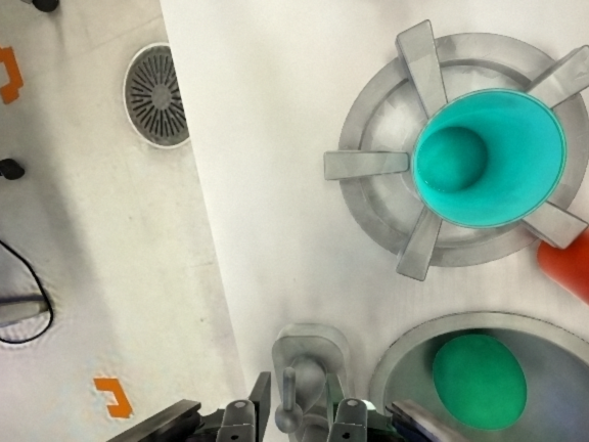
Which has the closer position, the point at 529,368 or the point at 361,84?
the point at 361,84

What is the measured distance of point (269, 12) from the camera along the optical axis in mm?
194

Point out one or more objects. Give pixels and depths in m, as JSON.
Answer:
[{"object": "faucet handle", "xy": [308, 390], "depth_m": 0.192}, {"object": "teal cup", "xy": [487, 149], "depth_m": 0.155}, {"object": "green ball", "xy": [483, 389], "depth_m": 0.201}]

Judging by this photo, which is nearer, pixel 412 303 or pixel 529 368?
pixel 412 303

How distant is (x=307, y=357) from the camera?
8.45 inches

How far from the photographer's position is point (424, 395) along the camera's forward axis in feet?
0.862

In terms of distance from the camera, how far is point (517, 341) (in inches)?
9.07

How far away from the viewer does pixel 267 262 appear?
0.232 metres

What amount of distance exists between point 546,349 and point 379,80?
0.751ft

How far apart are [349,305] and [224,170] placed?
0.452 ft

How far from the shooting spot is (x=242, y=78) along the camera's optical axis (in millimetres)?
209

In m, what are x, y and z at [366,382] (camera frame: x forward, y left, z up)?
(0.225, -0.056, -0.123)

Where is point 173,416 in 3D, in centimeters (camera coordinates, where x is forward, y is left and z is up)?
(11.3, 4.5, -7.3)

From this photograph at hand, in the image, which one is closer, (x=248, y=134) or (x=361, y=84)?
(x=361, y=84)

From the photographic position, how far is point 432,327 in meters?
0.197

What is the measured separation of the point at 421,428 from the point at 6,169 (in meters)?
1.233

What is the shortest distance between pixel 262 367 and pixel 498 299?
18.8 cm

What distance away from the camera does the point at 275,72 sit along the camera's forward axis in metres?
0.200
